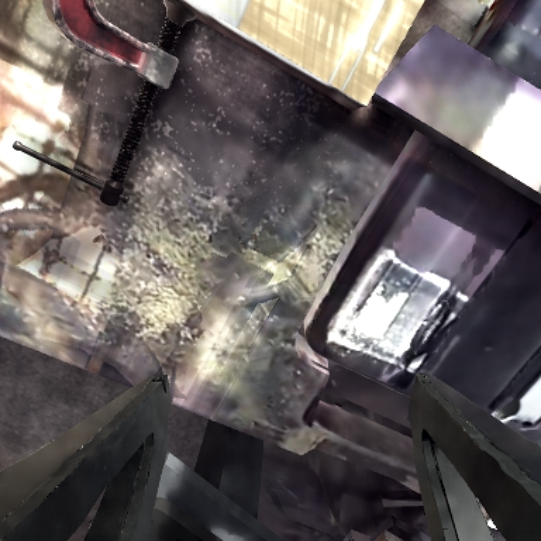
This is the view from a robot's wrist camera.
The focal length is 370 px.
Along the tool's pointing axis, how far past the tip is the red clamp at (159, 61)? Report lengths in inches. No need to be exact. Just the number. 6
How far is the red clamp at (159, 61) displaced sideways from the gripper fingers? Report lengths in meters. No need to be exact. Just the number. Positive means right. -0.07
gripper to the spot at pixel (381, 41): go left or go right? right
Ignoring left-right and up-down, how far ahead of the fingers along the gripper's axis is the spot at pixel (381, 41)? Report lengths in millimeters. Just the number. 139
